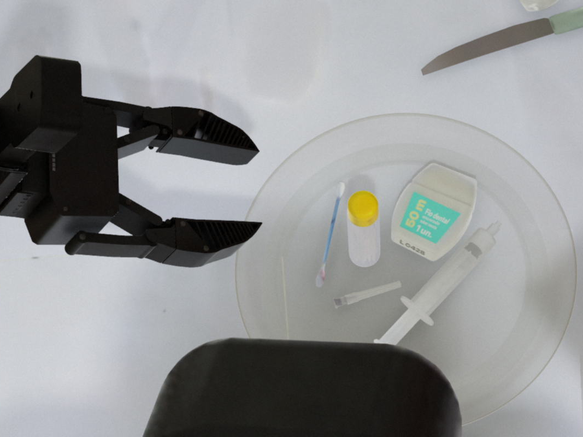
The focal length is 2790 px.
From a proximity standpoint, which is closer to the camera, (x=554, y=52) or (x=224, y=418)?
(x=224, y=418)

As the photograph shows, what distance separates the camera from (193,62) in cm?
202.4

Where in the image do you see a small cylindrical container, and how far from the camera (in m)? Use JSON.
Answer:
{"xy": [358, 251], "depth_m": 1.924}

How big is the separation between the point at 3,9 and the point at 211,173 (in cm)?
20.3

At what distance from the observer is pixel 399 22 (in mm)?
2029

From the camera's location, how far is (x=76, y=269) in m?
1.97

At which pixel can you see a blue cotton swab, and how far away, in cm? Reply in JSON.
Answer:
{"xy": [339, 194], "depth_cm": 196.8}

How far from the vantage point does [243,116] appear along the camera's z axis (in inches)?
79.01

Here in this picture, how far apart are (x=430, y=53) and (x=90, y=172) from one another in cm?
35.1

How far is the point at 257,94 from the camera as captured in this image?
201.3 centimetres

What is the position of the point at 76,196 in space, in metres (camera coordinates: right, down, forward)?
(-0.135, -0.014, 1.758)

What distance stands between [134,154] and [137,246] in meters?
0.23

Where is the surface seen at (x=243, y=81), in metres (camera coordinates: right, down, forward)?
(-0.034, -0.099, 2.017)

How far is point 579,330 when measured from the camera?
193.8 centimetres

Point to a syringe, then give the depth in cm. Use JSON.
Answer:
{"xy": [433, 290], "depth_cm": 192.7}

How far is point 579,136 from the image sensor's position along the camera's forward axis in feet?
6.53

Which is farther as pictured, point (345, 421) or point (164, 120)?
point (164, 120)

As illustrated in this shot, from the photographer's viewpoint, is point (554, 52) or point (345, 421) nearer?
point (345, 421)

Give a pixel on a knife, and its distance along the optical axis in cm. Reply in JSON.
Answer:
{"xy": [582, 20], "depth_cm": 201.4}

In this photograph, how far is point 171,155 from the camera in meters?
2.00
